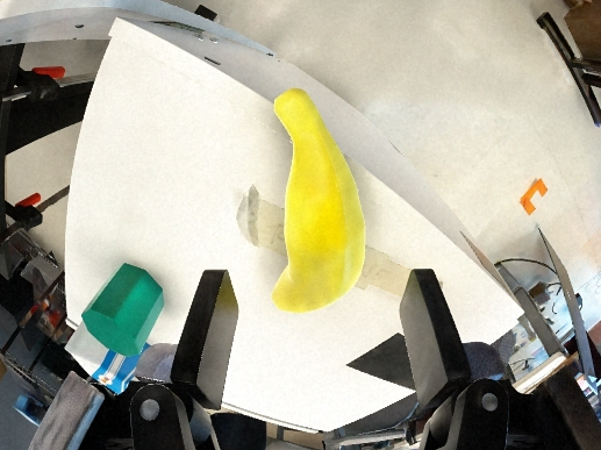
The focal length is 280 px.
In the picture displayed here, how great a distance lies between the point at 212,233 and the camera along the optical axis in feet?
0.429

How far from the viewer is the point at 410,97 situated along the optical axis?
811 millimetres

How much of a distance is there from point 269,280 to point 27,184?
1.786m

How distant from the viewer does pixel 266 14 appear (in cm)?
70.7

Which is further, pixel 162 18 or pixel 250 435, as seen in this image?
pixel 250 435

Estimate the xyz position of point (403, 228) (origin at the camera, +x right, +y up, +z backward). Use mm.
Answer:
(47, -1, -123)

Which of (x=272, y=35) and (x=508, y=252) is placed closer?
(x=272, y=35)

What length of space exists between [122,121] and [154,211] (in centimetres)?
4.6

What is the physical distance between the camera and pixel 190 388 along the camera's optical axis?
0.178ft

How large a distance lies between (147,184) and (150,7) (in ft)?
0.290

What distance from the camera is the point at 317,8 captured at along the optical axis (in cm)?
69.0

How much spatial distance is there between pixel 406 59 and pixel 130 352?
964mm

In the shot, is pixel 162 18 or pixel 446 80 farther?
pixel 446 80

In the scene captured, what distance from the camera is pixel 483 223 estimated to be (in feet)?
3.354

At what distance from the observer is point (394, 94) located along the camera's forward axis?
813mm

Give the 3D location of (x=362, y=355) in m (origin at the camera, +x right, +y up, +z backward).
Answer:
(0.041, -0.088, -0.174)

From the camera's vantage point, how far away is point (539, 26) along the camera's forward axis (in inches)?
22.88
